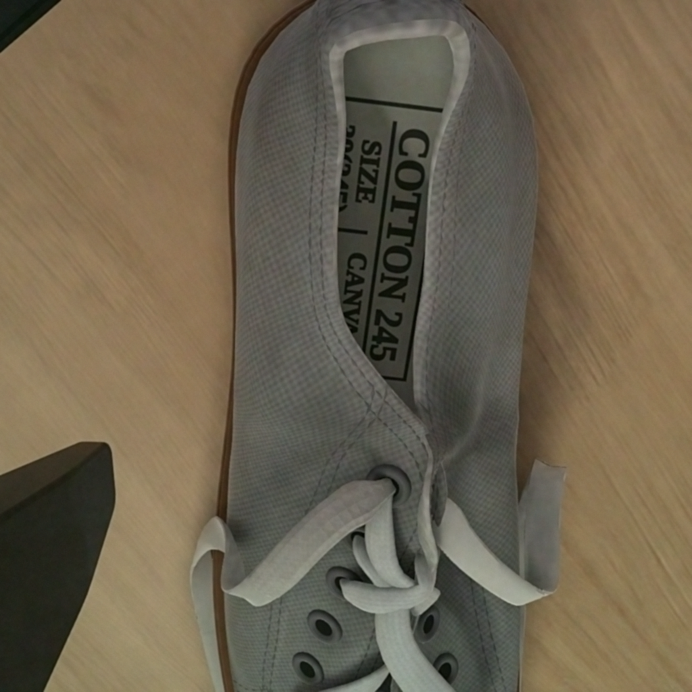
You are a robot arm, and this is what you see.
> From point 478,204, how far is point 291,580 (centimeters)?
Straight line: 8.0 cm.
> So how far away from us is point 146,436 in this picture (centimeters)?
Roughly 21.6 cm.
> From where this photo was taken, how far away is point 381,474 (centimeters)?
14.9 cm or so.
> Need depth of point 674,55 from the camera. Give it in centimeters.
Roughly 18.5 cm from the viewpoint.
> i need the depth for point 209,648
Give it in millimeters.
236 mm.
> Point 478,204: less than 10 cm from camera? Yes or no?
no
